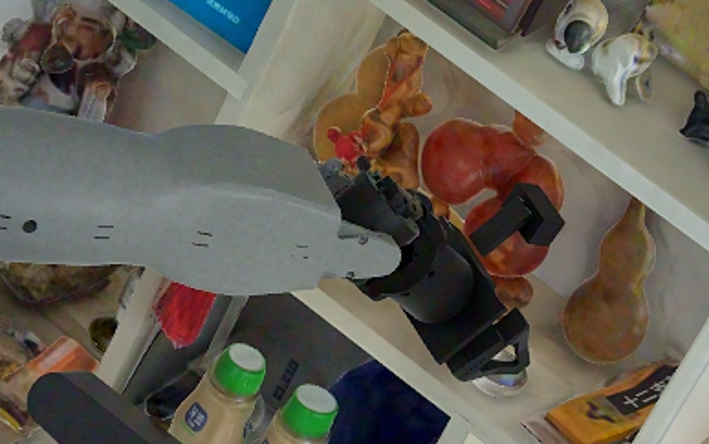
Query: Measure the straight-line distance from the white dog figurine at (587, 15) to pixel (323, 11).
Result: 0.23 meters
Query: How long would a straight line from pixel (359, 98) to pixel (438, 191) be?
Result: 0.11 meters
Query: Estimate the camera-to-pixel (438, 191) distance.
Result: 2.66 meters
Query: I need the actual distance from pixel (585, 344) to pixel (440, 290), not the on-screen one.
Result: 0.23 meters
